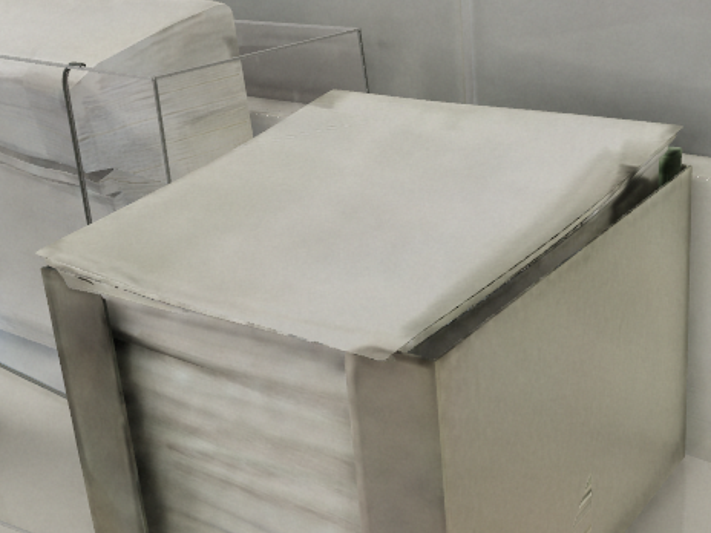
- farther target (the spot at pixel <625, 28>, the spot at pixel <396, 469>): The spot at pixel <625, 28>.
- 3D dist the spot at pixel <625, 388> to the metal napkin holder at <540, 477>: 6 cm.
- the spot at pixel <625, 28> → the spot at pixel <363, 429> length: 19 cm.
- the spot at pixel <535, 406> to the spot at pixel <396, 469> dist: 5 cm.
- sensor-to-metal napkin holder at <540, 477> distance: 31 cm.
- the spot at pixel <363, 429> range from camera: 27 cm.
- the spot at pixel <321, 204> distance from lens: 34 cm.
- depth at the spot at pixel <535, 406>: 30 cm.
